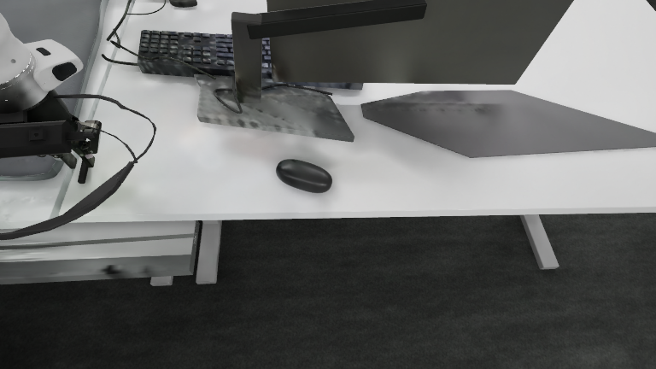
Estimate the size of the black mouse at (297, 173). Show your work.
Actual span ≈ 10.7 cm
Edges: (276, 167), (331, 185)
Span in pixels = sqrt((331 - 276)^2 + (185 - 167)^2) = 58 px
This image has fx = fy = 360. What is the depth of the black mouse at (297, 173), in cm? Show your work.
Depth = focal length * actual span / span in pixels = 360 * 10.7 / 58 = 66.4 cm
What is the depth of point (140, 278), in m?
1.33
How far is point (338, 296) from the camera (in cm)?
135.4
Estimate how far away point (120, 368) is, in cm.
118.0
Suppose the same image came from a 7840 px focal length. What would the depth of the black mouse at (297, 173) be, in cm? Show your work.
Depth = focal length * actual span / span in pixels = 7840 * 10.7 / 58 = 1446.3 cm
